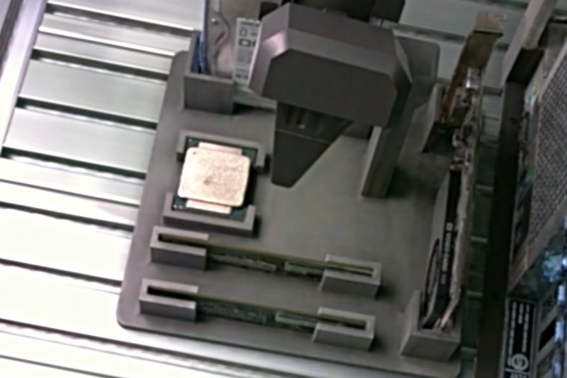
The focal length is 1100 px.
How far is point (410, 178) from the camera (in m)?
0.743
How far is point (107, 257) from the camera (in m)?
0.712
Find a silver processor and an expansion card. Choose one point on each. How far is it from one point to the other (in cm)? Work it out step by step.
Silver processor: at (219, 187), depth ≈ 71.3 cm
Expansion card: at (462, 81), depth ≈ 69.8 cm
Gap in the image plane ≈ 16.8 cm
Depth gap = 71.3 − 69.8 = 1.5 cm
Total distance = √(gap in the image plane² + depth gap²) = √(16.8² + 1.5²) = 16.9 cm
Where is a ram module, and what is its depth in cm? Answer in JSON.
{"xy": [272, 263], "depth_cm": 69.3}
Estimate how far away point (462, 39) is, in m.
0.810
